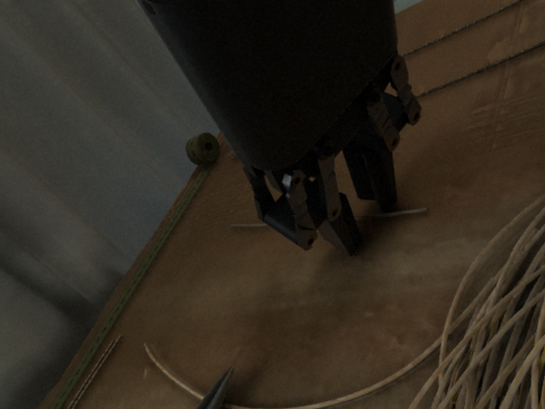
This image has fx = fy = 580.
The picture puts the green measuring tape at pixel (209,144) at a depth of 61.1 cm.
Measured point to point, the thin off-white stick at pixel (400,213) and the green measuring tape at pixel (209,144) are 30.9 cm apart.
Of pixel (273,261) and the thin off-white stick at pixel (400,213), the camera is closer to the thin off-white stick at pixel (400,213).
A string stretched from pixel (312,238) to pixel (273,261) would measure 11.5 cm.
